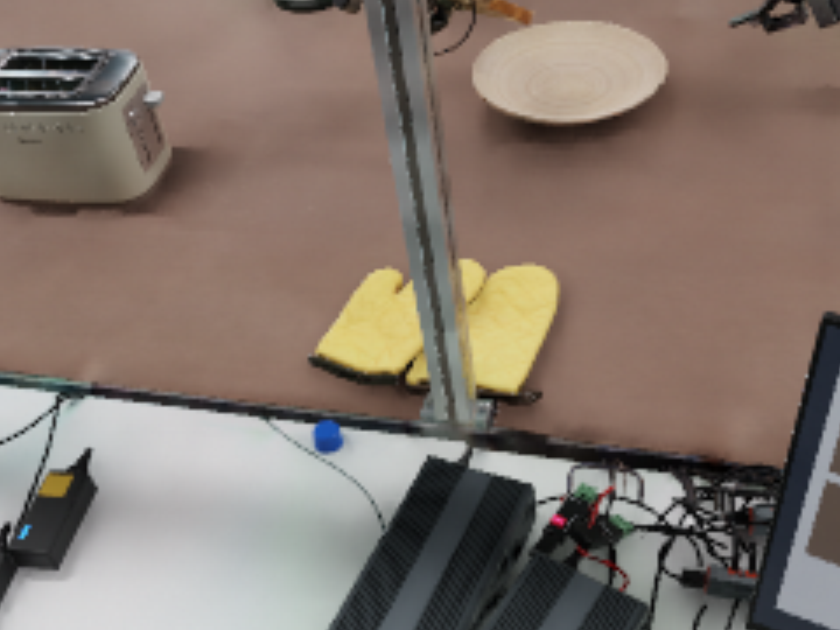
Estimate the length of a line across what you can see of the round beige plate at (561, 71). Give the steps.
True size ≈ 30.2 cm
Opposite edges: (472, 73), (667, 73)
Apparent size = 667 - 472 = 195 px
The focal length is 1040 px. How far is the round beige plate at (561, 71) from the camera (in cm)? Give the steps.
Depth = focal length × true size / apparent size = 1040 × 30.2 / 195 = 161.1 cm
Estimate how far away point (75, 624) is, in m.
1.03
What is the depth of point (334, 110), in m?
1.65
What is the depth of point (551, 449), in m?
1.15
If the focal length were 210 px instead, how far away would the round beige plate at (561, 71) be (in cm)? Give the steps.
Depth = focal length × true size / apparent size = 210 × 30.2 / 195 = 32.5 cm
